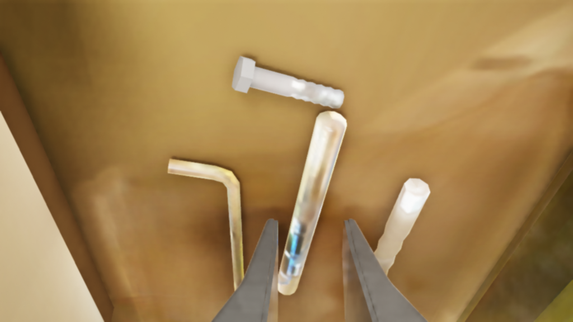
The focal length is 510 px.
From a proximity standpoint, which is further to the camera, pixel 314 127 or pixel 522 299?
pixel 522 299

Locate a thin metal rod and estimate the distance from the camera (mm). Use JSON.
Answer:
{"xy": [316, 186], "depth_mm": 128}

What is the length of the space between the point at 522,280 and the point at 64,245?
145 mm

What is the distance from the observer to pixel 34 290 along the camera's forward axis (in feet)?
0.38

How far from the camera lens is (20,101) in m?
0.11

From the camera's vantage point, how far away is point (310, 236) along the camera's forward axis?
14.5cm

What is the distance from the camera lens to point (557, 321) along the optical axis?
19.9 cm

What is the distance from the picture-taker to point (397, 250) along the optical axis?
0.497 feet

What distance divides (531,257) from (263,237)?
0.09 meters

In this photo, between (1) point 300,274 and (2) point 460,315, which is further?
(2) point 460,315

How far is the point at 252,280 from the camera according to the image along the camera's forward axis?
0.11 m

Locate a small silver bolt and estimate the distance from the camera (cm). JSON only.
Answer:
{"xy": [291, 87], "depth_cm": 10.7}

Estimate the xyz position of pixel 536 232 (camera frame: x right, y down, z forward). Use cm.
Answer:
(7.5, 2.1, 15.1)

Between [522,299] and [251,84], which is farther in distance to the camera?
[522,299]

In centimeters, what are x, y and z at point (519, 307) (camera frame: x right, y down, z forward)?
(8.6, 5.4, 18.6)

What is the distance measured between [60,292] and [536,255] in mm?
141

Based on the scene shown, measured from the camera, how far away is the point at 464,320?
0.19 m

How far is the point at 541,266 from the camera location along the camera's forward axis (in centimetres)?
16.6

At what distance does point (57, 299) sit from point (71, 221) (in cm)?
2.3
